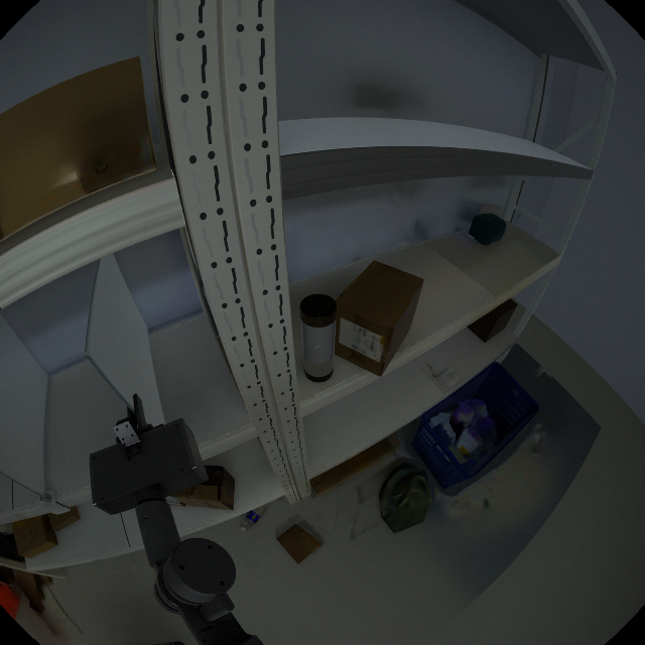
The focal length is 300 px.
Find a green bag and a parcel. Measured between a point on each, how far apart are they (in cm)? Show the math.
Green bag: at (397, 502), depth ≈ 114.3 cm
Parcel: at (376, 323), depth ≈ 55.9 cm
Offset in the image plane ≈ 85.2 cm
Depth offset = 114.3 − 55.9 = 58.4 cm
Total distance = √(offset in the image plane² + depth offset²) = √(85.2² + 58.4²) = 103.3 cm
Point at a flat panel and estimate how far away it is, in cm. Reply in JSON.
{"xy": [109, 338], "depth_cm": 38.7}
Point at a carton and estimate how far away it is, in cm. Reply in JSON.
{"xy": [102, 131], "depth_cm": 19.9}
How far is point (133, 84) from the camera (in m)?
0.18
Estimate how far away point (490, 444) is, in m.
1.37
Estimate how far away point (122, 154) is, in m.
0.23
